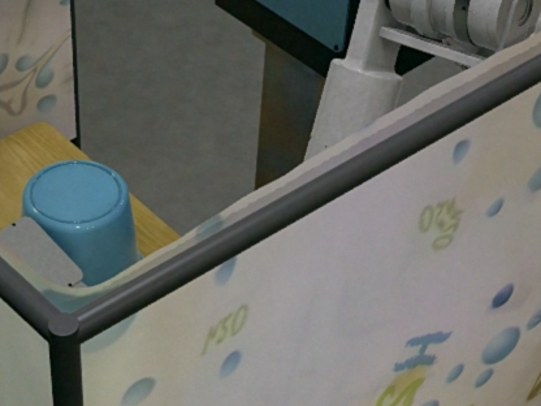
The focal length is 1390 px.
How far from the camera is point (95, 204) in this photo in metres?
1.97

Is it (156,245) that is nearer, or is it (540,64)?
(540,64)

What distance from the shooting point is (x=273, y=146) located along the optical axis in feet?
6.71

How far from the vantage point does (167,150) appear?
346.0 cm

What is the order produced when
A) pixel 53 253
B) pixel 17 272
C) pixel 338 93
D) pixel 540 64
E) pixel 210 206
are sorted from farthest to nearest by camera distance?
pixel 210 206 → pixel 53 253 → pixel 338 93 → pixel 540 64 → pixel 17 272

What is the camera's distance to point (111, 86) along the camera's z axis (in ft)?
11.91

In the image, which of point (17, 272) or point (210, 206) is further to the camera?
point (210, 206)

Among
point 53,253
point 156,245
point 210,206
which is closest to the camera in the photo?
point 53,253

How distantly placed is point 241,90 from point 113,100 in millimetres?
335

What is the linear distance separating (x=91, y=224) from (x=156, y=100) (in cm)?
168.9

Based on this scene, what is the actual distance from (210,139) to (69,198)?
5.042 ft

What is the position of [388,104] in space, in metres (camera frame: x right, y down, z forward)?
(0.113, -0.094, 1.346)

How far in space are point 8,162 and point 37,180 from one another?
30.1cm

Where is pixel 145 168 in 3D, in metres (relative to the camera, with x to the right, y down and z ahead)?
(-0.307, -0.084, 3.404)

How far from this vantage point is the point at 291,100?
1.96 metres

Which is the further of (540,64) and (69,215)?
(69,215)

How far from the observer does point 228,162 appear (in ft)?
11.29

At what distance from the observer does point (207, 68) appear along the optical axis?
146.23 inches

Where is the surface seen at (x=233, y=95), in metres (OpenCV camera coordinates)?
(-0.097, -0.279, 3.636)

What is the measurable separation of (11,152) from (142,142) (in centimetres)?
118.6

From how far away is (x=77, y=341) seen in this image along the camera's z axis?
94.7 centimetres

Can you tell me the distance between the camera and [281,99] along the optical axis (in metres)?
1.98

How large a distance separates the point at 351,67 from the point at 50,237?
726 mm
